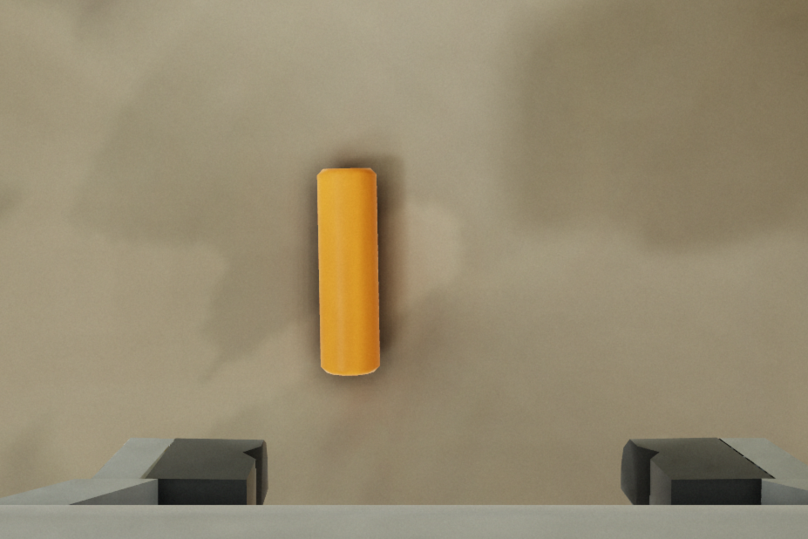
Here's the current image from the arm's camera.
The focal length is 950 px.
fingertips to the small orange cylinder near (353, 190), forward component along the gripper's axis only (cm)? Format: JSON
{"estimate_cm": 9.1}
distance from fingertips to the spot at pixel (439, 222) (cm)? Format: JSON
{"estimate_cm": 10.8}
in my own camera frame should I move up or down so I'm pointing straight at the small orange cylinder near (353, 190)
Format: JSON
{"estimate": "up"}
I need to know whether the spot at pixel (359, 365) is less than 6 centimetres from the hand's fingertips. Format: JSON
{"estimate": false}
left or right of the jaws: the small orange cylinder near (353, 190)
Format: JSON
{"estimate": "left"}
